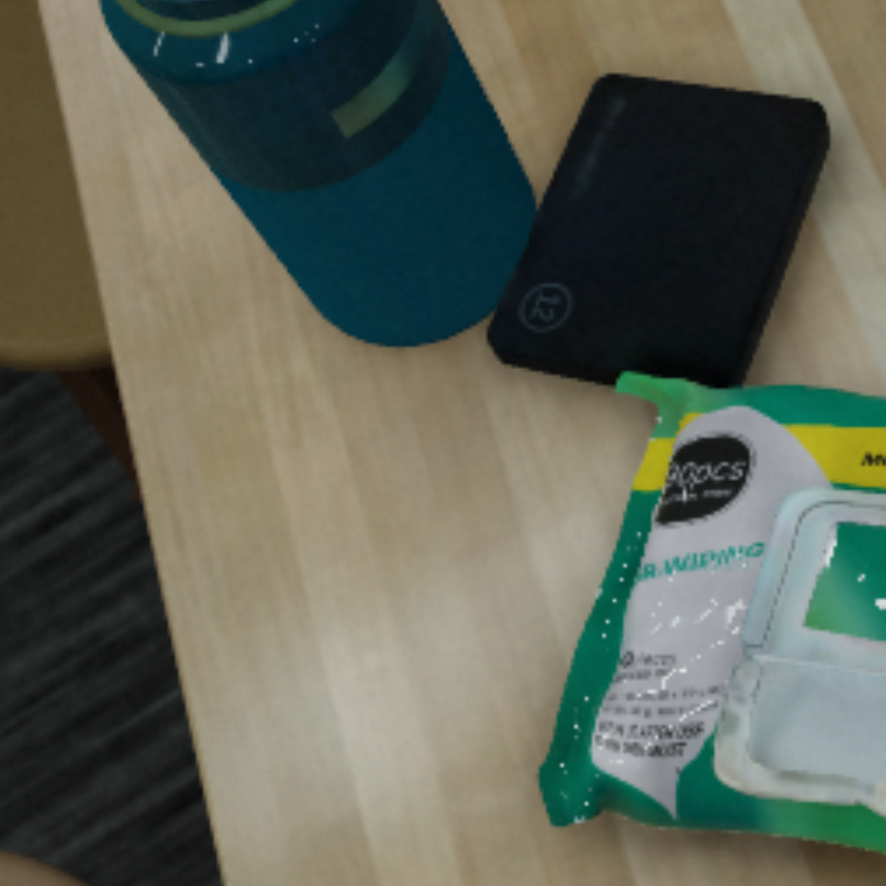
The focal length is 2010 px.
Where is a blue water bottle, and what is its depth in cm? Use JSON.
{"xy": [362, 194], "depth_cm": 63.3}
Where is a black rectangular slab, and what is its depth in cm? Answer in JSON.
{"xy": [712, 243], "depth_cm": 69.6}
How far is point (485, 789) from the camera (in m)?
0.653
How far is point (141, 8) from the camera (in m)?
0.573
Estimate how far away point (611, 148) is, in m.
0.725
